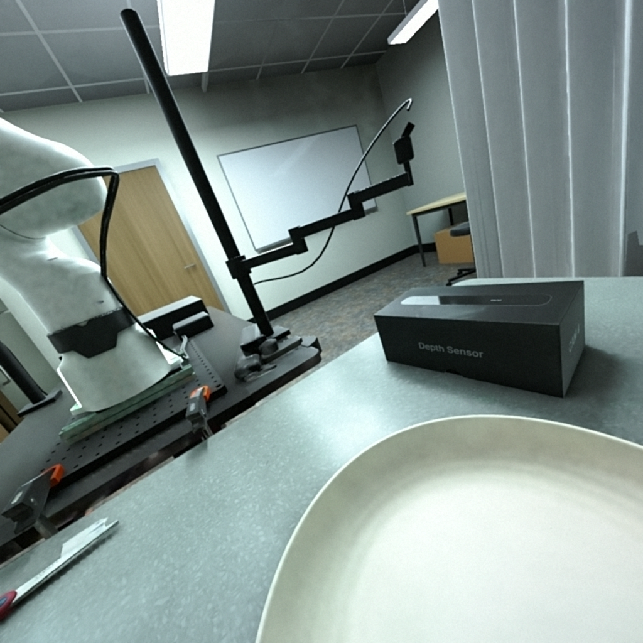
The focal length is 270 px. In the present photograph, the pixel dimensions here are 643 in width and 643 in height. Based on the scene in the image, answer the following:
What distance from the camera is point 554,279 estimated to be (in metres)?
0.47

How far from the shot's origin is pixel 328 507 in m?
0.20

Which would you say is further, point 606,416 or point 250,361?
point 250,361

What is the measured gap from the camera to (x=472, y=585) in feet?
0.49

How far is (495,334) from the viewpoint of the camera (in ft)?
0.87

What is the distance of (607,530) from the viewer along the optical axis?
151mm

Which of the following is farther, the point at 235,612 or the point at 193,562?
the point at 193,562

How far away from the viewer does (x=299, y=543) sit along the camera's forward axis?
176 millimetres

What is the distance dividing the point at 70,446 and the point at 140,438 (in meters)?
0.14

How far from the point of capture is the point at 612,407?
22.3cm

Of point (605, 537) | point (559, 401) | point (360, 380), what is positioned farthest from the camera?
point (360, 380)

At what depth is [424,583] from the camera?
6.17 inches

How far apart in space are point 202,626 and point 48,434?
0.60 meters

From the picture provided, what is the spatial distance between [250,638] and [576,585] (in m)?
0.18

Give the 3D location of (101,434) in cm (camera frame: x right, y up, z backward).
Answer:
(-35.1, -18.1, -43.3)

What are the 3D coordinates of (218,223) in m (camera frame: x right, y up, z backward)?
(-0.202, 0.191, -0.531)

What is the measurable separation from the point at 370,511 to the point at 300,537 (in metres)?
0.06
